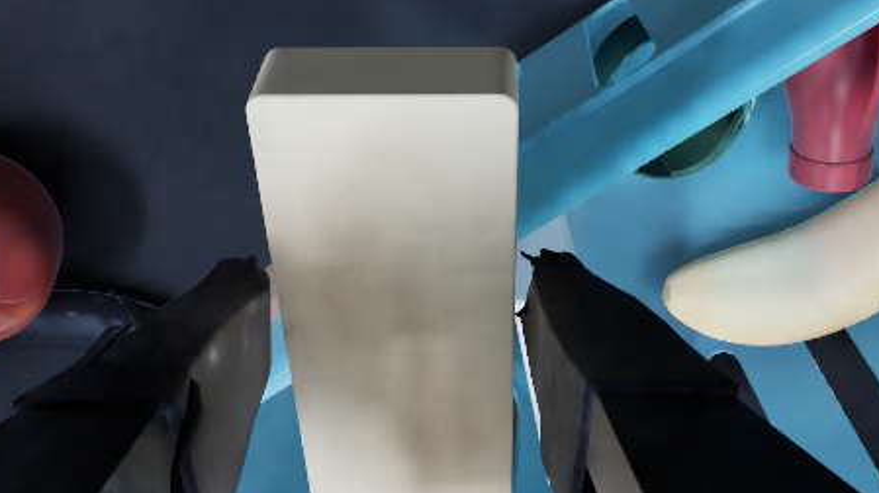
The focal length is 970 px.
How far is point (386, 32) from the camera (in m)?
0.262
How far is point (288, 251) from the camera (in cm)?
10.0
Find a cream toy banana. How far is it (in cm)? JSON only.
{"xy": [735, 292], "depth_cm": 27.0}
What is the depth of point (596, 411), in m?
0.080
